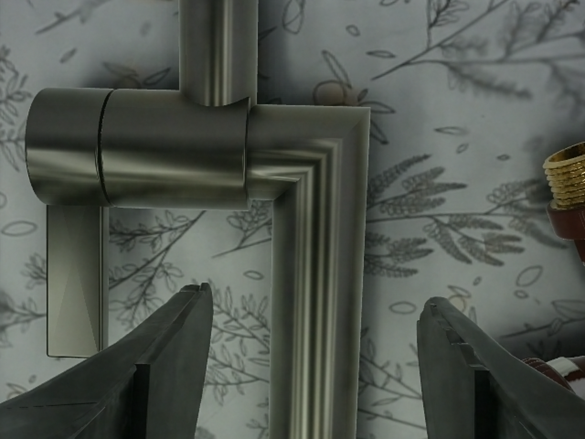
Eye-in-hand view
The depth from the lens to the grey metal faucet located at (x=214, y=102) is 6.9 in.
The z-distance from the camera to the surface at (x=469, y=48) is 7.7 in.
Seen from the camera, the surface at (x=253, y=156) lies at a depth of 6.9 in.
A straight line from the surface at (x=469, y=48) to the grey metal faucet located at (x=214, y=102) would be 3.0 in long.
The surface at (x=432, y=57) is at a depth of 7.7 in.
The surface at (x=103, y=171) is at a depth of 6.9 in.
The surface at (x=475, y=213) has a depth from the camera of 8.0 in.
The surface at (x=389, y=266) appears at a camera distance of 8.2 in.
